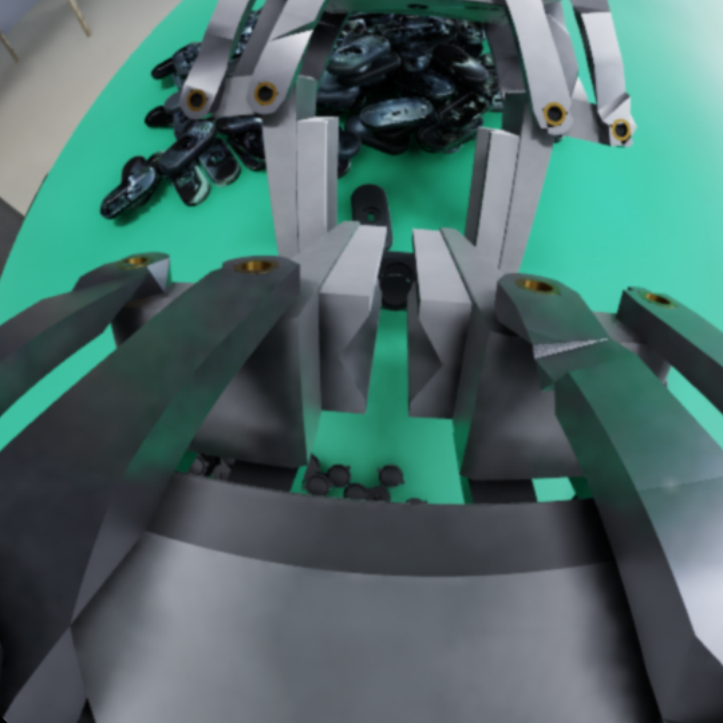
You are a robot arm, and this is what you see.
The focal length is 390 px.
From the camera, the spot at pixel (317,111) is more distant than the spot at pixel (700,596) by 21 cm.
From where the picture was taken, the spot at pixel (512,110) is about 9 cm away.
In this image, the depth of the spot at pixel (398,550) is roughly 2 cm.
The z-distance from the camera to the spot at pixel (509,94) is 9 cm.
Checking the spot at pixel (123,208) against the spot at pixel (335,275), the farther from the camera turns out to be the spot at pixel (123,208).
